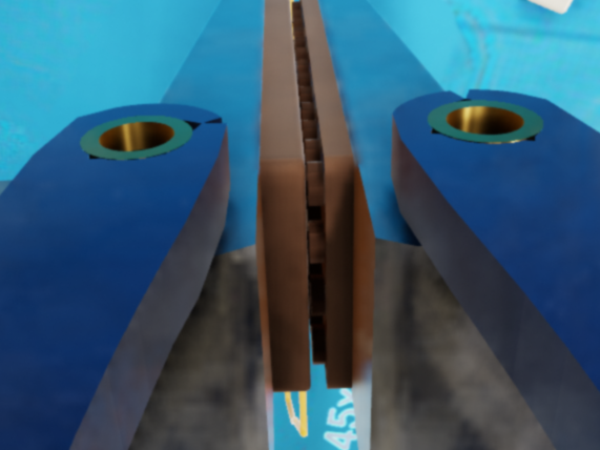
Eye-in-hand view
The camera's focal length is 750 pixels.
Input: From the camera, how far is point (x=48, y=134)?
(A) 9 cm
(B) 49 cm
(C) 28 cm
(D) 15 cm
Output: (D)
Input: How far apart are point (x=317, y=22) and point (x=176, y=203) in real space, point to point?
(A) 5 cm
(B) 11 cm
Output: (A)
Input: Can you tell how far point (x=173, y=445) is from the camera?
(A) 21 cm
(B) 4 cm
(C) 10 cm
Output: (B)
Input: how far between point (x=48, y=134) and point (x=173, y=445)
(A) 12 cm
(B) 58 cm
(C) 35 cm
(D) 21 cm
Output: (A)
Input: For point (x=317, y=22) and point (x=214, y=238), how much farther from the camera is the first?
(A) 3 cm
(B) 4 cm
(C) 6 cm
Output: (B)
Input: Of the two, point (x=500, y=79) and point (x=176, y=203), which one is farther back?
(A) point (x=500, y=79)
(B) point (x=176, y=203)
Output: (A)
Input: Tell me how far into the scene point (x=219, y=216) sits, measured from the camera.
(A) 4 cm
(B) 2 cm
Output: (A)
